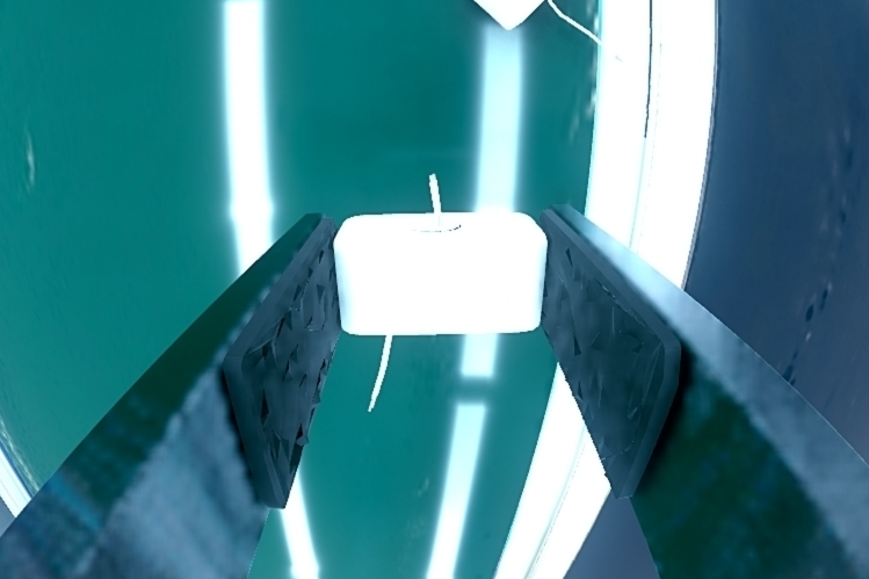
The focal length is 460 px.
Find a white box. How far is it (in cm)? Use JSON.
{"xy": [403, 282], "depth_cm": 7.9}
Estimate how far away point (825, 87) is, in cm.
10.3
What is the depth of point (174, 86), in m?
0.128
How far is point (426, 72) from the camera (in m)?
0.122
